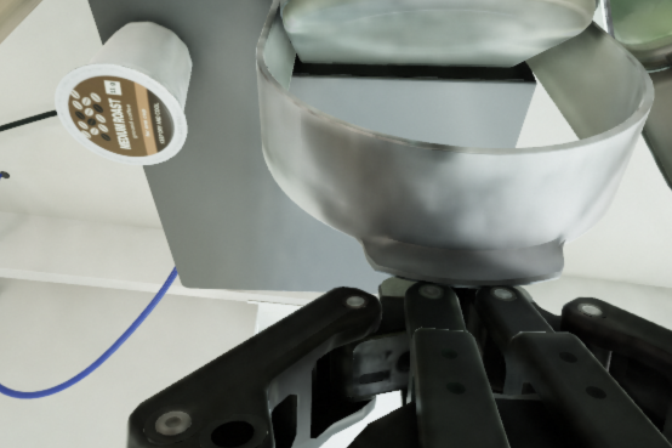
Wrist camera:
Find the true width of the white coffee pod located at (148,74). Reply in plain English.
I'd estimate 57 mm.

